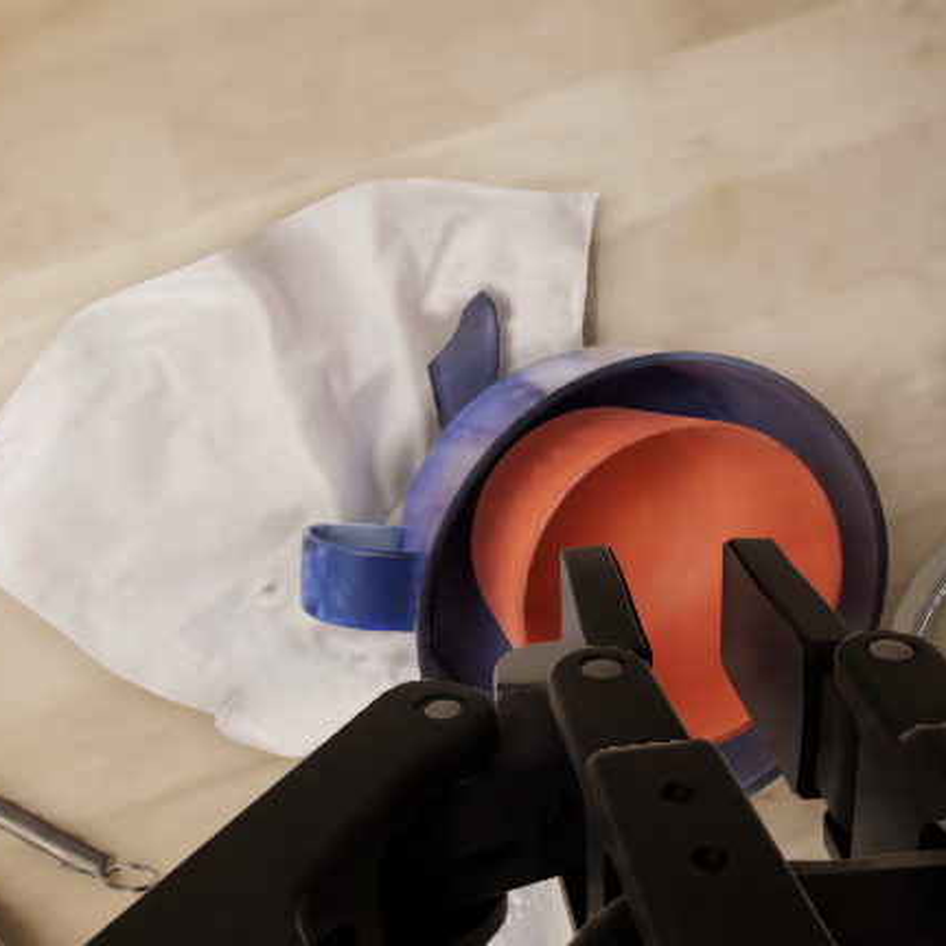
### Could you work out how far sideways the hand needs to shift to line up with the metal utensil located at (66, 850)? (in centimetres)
12.7 centimetres left

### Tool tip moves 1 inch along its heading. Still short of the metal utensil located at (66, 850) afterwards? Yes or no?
yes

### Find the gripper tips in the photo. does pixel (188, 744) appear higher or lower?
lower

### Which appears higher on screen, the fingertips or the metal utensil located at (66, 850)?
the fingertips

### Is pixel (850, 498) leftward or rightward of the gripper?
right

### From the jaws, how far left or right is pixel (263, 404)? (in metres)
0.072 metres left

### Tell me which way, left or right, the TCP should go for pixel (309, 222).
left

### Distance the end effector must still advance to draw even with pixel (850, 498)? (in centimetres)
7.7 centimetres

